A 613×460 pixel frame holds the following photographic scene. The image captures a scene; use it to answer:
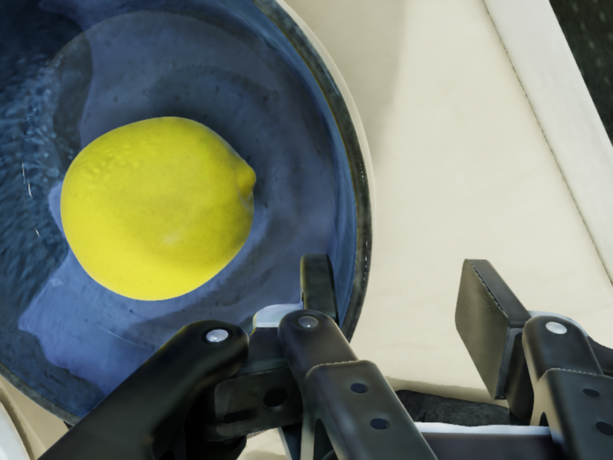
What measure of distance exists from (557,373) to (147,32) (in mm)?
191

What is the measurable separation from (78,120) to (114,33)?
4.2 cm

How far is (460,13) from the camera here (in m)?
0.217

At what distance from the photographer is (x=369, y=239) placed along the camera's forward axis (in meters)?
0.181

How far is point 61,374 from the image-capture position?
25.8 centimetres

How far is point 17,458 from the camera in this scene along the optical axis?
0.278 metres

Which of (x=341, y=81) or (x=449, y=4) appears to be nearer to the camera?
(x=341, y=81)

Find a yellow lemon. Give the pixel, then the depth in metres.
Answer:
(149, 219), 0.195 metres

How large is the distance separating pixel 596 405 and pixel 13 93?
23.3 cm

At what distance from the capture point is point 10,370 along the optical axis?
0.248 metres

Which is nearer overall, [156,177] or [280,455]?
[156,177]

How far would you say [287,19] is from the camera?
16.6 centimetres

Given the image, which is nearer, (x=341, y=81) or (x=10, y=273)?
(x=341, y=81)

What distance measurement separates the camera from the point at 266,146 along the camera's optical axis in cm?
23.8

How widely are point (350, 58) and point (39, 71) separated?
124 mm

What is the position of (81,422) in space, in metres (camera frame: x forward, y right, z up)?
(0.092, -0.034, -0.029)

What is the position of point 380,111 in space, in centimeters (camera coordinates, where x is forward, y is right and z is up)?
(23.5, 2.9, 4.6)

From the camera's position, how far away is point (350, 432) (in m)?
0.086
